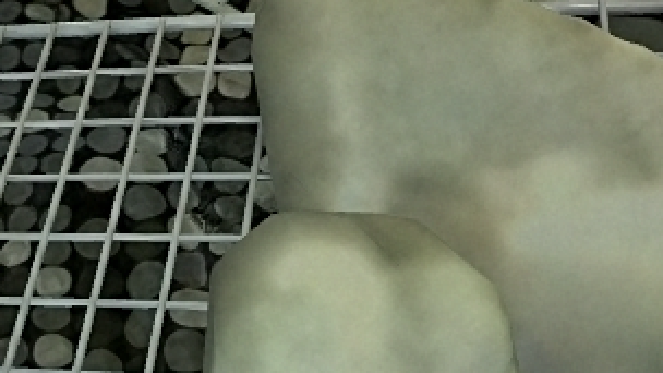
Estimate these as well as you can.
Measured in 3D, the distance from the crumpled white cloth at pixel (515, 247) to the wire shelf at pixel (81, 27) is 226 millimeters.
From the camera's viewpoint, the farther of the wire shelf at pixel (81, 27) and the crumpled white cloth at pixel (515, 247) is the wire shelf.
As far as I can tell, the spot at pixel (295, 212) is 183 millimeters from the camera.
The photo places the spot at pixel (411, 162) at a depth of 238 millimeters.
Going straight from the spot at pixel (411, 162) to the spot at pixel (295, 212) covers 66 millimeters.
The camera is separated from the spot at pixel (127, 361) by 447 millimeters.
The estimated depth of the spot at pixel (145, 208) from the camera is 496 millimeters.
